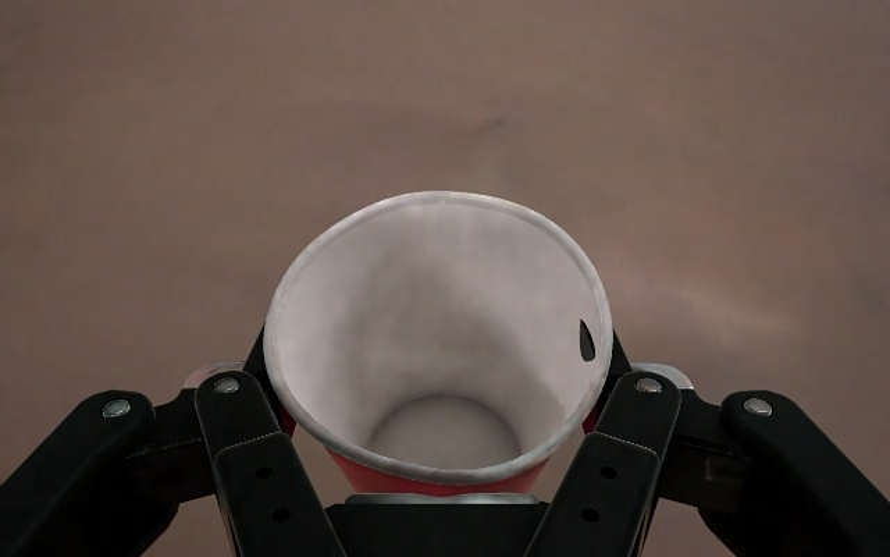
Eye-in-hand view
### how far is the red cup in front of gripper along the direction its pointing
around 0.022 m

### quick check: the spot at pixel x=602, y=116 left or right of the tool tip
right

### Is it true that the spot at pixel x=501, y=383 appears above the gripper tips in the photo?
no

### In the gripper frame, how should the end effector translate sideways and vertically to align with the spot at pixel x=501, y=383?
right 0.019 m, then down 0.035 m

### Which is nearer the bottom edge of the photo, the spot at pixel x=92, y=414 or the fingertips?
the spot at pixel x=92, y=414

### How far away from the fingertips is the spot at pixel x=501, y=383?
around 0.043 m

